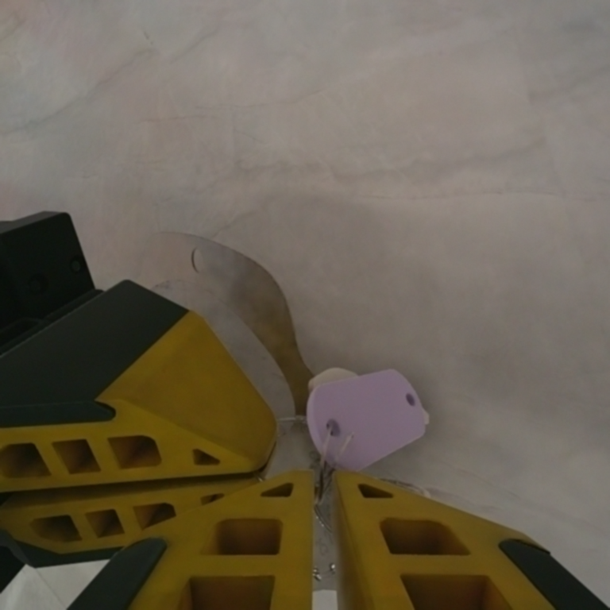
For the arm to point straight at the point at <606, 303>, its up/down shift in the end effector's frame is 0.02 metres up.
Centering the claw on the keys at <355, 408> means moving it 0.01 metres right and 0.01 metres up.
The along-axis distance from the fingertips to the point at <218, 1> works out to 0.24 metres.
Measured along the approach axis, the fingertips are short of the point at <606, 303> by 0.06 metres.
